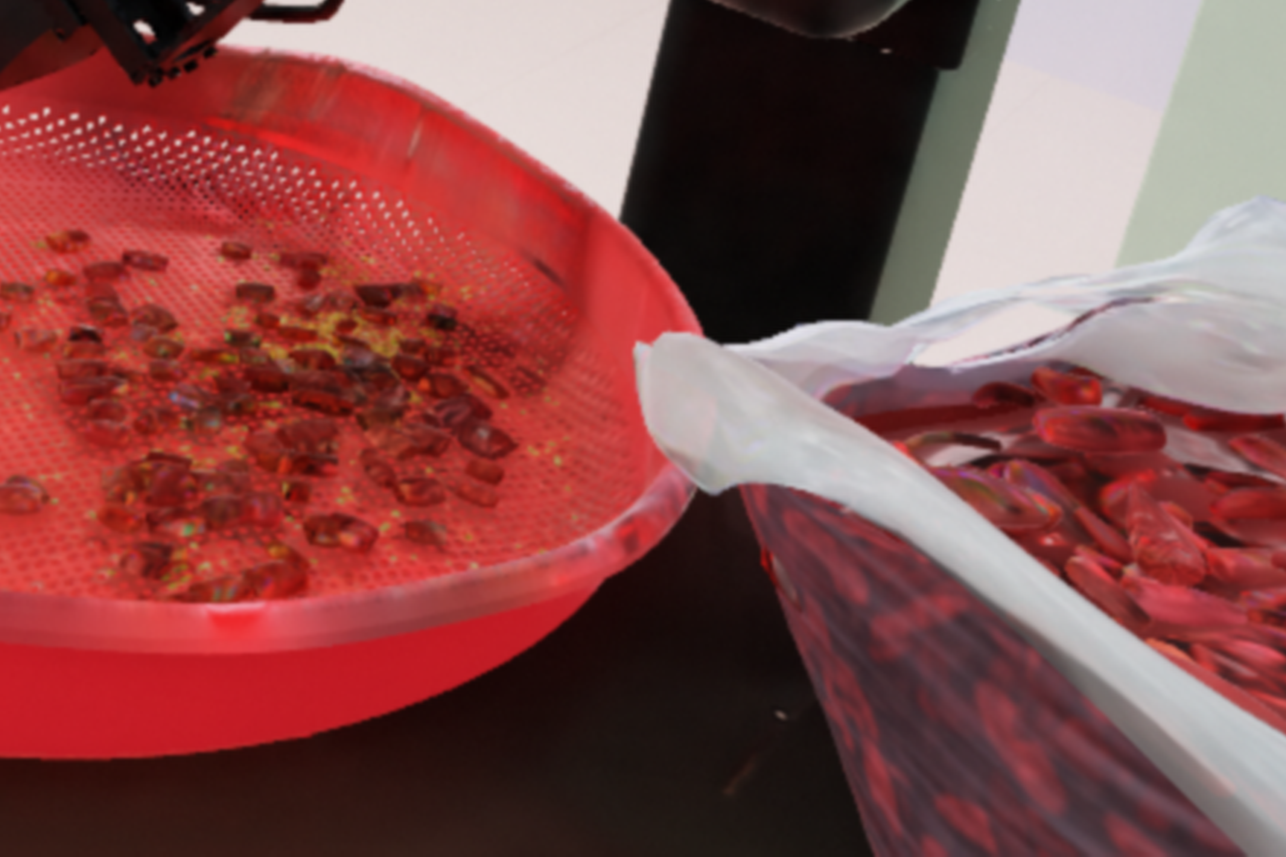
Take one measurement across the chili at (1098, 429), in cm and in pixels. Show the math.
True size ~ 4.3 cm
Edge pixels: (1035, 429), (1162, 429)
Size in pixels = 1162 - 1035 = 127 px
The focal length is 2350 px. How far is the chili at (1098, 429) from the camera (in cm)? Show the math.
Depth = focal length * true size / size in pixels = 2350 * 4.3 / 127 = 79.6 cm
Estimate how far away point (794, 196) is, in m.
1.233
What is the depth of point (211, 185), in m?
1.111
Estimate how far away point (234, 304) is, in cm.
99.4
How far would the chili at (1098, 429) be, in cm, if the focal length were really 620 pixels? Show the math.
Depth = focal length * true size / size in pixels = 620 * 4.3 / 127 = 21.0 cm
